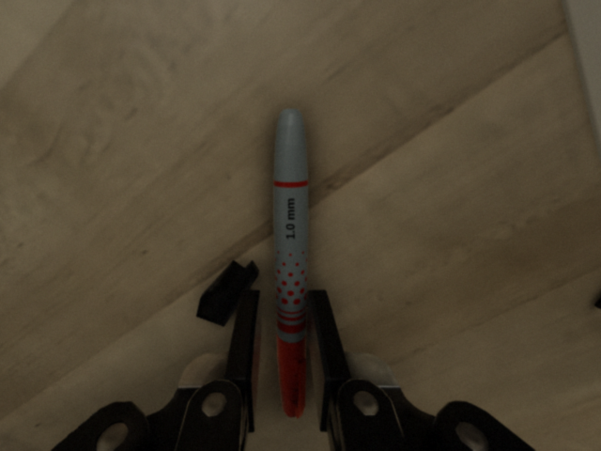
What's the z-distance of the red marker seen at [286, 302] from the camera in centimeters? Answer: 9 centimetres.
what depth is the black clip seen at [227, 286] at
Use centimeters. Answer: 10 centimetres.
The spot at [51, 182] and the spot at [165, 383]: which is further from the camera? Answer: The spot at [165, 383].
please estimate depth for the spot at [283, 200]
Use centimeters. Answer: 8 centimetres.
